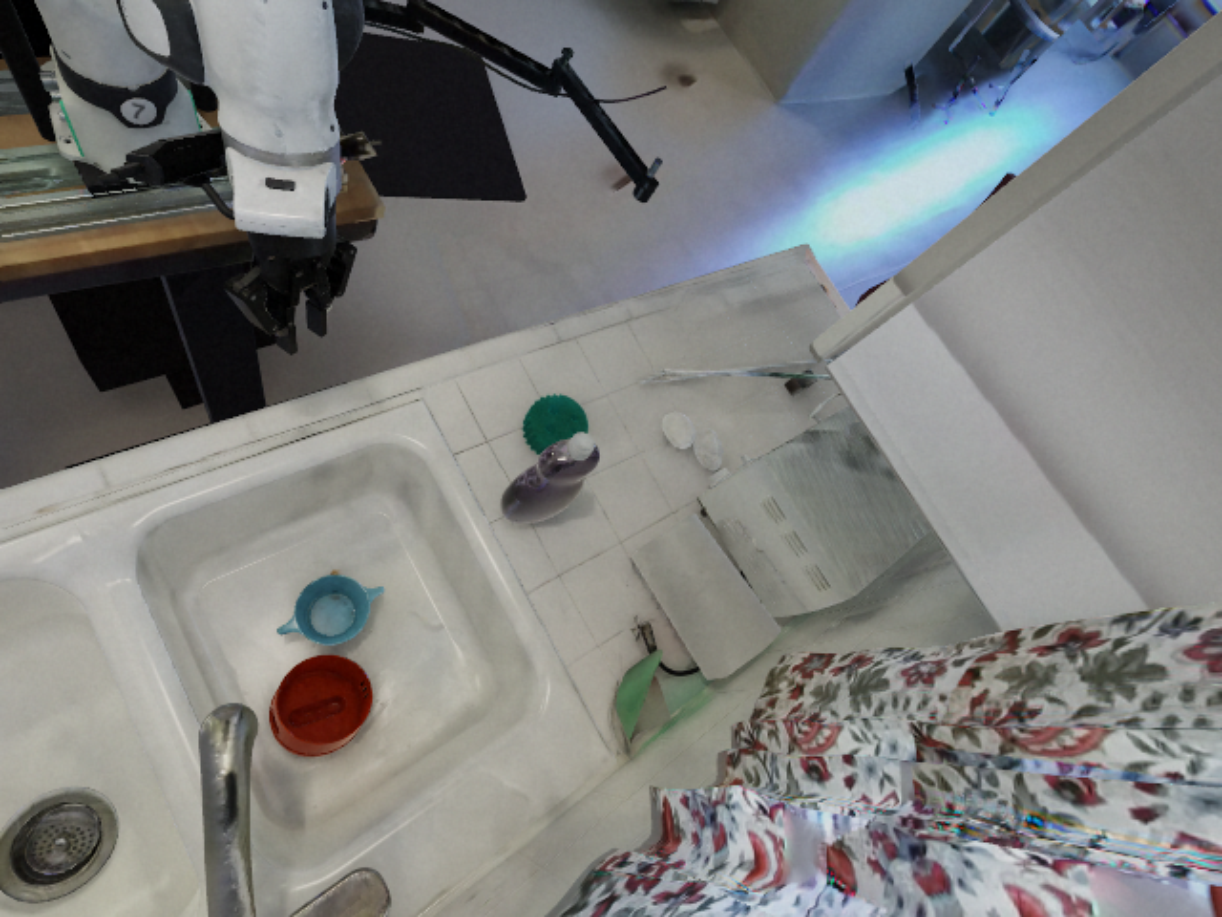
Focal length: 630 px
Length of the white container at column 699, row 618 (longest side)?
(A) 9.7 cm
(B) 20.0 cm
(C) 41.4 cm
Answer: (B)
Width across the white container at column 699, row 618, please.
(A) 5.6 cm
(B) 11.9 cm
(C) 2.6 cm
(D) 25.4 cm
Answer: (B)
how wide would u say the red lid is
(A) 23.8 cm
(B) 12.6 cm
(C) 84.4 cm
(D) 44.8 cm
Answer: (B)
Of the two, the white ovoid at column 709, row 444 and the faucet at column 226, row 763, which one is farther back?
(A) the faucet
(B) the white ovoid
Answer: (B)
